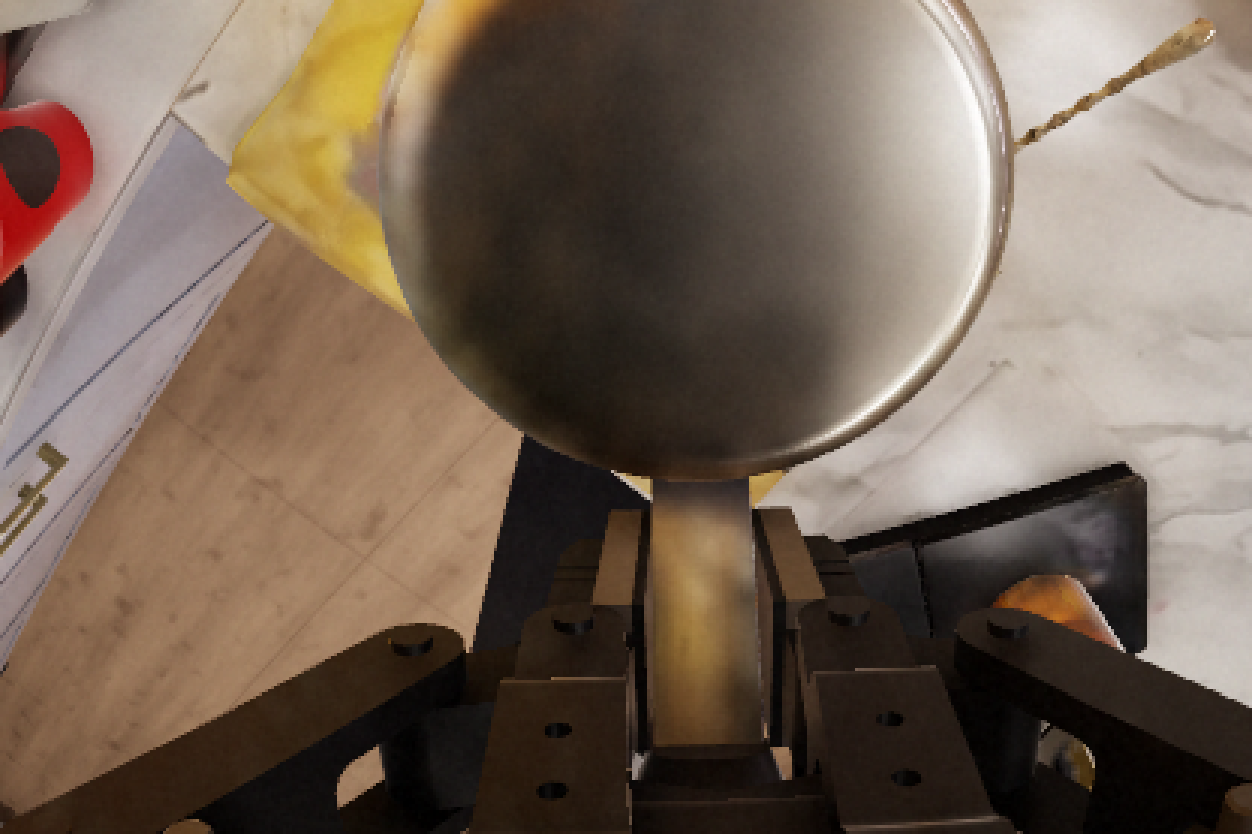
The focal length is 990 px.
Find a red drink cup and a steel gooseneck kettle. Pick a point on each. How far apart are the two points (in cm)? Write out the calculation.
Red drink cup: pixel (1, 155), depth ≈ 33.8 cm
Steel gooseneck kettle: pixel (669, 133), depth ≈ 12.1 cm
Gap across the image ≈ 28.2 cm
Depth gap = 33.8 - 12.1 = 21.7 cm
Distance = √(gap across the image² + depth gap²) = √(28.2² + 21.7²) = 35.6 cm
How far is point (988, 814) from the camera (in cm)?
6.6
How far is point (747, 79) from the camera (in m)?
0.119
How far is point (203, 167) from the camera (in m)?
0.622
